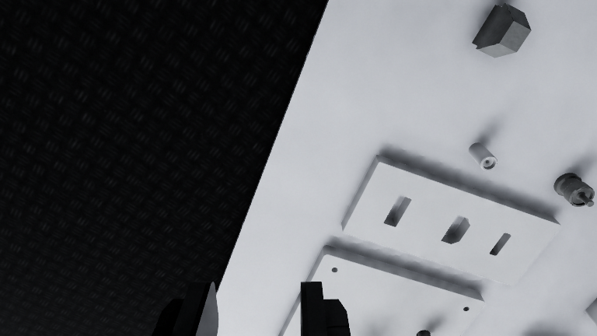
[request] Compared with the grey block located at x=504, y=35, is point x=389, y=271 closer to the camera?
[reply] No
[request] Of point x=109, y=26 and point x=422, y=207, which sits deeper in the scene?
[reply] point x=422, y=207
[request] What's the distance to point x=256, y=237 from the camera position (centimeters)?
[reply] 24.2
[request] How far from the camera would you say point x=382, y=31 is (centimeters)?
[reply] 18.9
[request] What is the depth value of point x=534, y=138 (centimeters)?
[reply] 21.3
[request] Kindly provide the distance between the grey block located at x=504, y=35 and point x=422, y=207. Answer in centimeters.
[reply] 9.6
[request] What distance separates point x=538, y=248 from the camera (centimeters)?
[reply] 23.5
